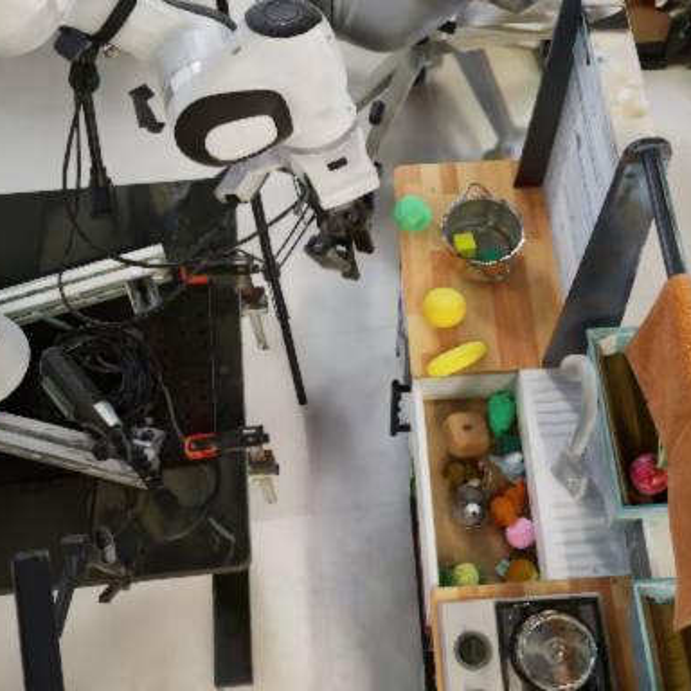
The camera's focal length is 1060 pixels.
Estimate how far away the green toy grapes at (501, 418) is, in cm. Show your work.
Real size ≈ 7.7 cm
Edges: (501, 390), (501, 437)
Apparent size = 437 − 390 = 47 px
Distance = focal length × real size / apparent size = 1060 × 7.7 / 47 = 173.7 cm
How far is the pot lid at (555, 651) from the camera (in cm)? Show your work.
Real size ≈ 10.0 cm
Edges: (518, 651), (597, 651)
Apparent size = 597 − 518 = 79 px
Distance = focal length × real size / apparent size = 1060 × 10.0 / 79 = 134.2 cm
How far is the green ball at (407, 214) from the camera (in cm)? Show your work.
Real size ≈ 6.0 cm
Edges: (394, 214), (431, 214)
Apparent size = 431 − 394 = 37 px
Distance = focal length × real size / apparent size = 1060 × 6.0 / 37 = 171.9 cm
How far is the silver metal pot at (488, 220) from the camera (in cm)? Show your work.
Real size ≈ 14.0 cm
Edges: (457, 272), (505, 199)
Apparent size = √((505 − 457)² + (272 − 199)²) = 87 px
Distance = focal length × real size / apparent size = 1060 × 14.0 / 87 = 170.6 cm
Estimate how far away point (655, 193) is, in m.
1.143
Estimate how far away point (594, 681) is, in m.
1.381
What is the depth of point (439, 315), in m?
1.601
